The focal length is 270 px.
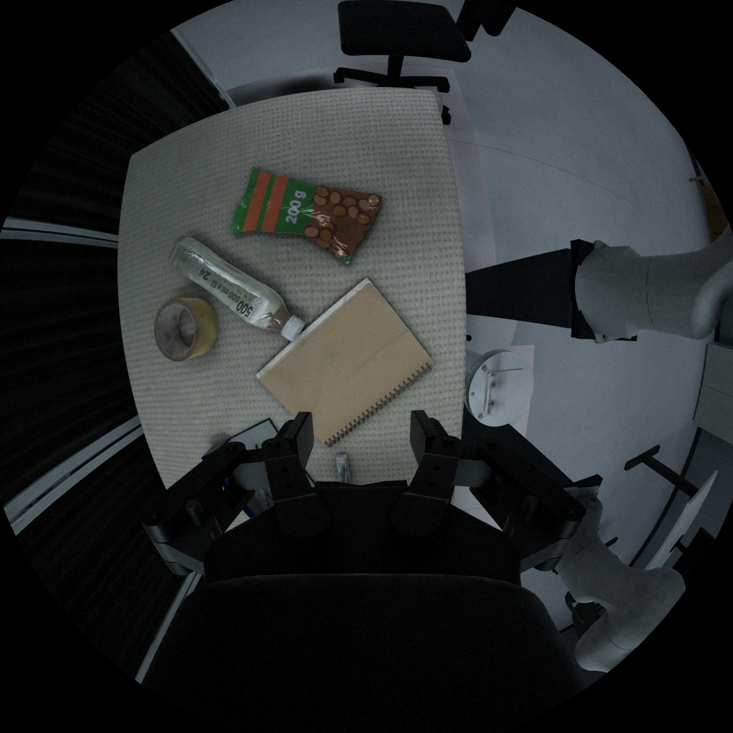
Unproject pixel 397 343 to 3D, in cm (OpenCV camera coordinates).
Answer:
(4.2, -3.1, 35.7)

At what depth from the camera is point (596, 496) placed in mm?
436

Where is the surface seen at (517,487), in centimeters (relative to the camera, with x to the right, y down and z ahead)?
(5.1, 4.1, 7.5)

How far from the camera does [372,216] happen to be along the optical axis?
316mm

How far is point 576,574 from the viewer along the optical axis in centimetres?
27.2

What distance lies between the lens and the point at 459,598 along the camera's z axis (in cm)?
2.1

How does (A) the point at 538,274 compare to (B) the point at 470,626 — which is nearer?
(B) the point at 470,626

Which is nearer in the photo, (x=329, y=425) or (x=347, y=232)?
(x=347, y=232)

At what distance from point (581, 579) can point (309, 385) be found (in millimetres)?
590

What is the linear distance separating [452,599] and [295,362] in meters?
0.357

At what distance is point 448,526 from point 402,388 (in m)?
0.321

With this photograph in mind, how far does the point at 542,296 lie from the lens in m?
0.435

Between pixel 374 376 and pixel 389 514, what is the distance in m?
0.300

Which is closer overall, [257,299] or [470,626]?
[470,626]

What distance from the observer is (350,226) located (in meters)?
0.315

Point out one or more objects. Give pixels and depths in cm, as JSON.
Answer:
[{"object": "clear plastic bottle", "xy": [247, 304], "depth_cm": 30.6}, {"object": "brown spiral notebook", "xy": [373, 345], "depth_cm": 35.7}]

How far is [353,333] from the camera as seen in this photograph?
0.353 meters

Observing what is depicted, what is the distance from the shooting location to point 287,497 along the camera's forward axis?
6.6 cm
